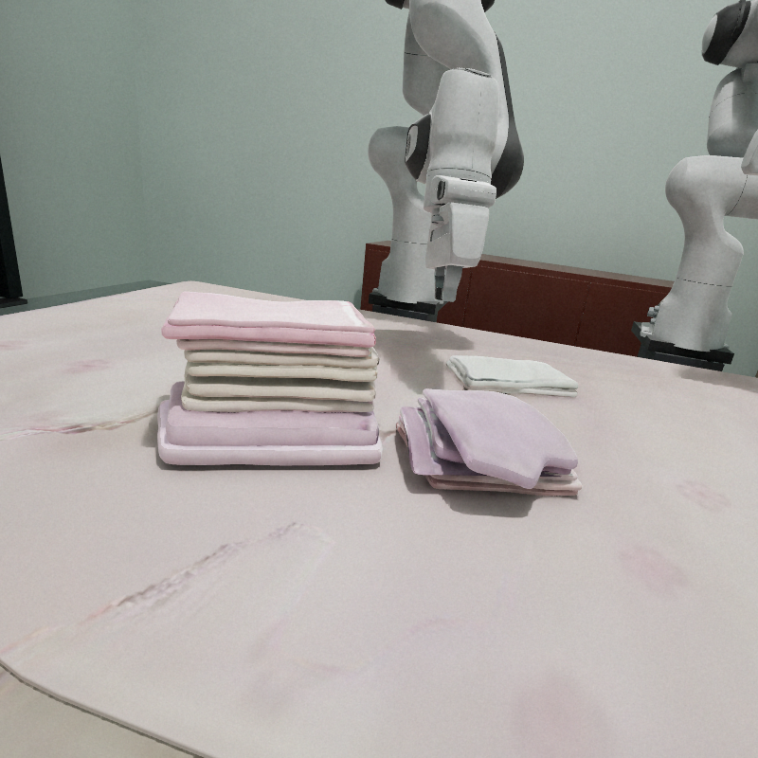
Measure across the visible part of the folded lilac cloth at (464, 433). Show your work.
Physical size ≈ 16.4 cm
Edge pixels: (403, 426), (573, 448)
Apparent size = √((573 − 403)² + (448 − 426)²) = 171 px
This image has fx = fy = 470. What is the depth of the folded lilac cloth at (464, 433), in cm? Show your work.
Distance from the camera = focal length × physical size / apparent size = 470 × 16.4 / 171 = 45.1 cm
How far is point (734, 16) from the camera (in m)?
0.94
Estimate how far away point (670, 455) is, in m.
0.57
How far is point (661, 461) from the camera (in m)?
0.55
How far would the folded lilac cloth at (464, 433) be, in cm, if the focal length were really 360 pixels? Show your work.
Distance from the camera = focal length × physical size / apparent size = 360 × 16.4 / 171 = 34.5 cm
